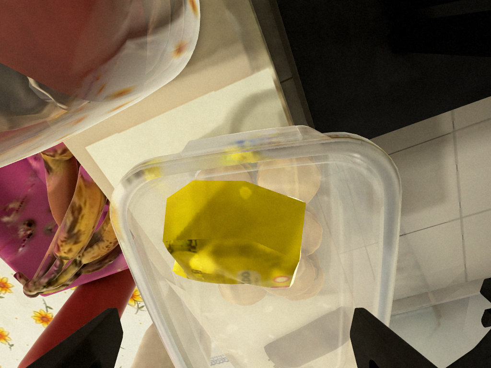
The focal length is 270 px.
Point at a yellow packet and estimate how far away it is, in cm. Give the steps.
Pixel: (250, 213)
Edges: (164, 225), (301, 238)
Size in pixels = √((301 − 164)² + (238 − 225)²) = 138 px
Physical size ≈ 5.6 cm
Distance from the camera = focal length × physical size ÷ size in pixels = 270 × 5.6 ÷ 138 = 11.0 cm
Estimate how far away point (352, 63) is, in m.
0.781
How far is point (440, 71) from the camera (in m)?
0.786
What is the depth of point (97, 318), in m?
0.086
